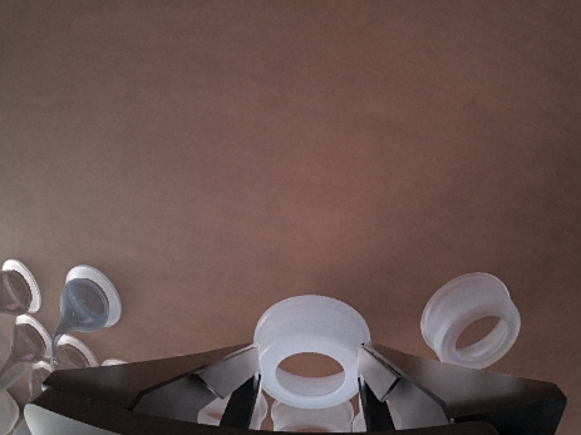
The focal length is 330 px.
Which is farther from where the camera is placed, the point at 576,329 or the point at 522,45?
the point at 576,329

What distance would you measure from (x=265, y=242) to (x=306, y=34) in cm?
7.6

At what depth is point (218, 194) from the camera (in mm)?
118

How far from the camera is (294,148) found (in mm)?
111

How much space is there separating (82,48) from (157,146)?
0.057 meters

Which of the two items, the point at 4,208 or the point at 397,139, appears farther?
the point at 4,208

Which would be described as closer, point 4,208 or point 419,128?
point 419,128

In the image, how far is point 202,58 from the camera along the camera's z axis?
103 mm

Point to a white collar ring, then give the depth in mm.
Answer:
(279, 337), 97 mm

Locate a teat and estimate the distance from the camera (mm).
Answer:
(89,290), 126 mm

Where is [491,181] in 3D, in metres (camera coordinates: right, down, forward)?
(0.076, -0.015, 0.107)

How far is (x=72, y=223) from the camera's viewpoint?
0.419ft

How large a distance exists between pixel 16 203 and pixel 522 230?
239 mm

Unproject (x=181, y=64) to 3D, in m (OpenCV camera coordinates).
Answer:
(-0.040, -0.055, 0.104)

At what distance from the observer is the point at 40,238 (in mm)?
132

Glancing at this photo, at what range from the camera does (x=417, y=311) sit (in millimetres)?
127

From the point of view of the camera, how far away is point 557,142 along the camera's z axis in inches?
3.88

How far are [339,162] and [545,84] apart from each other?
9.0 centimetres

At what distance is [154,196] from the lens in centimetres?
12.0
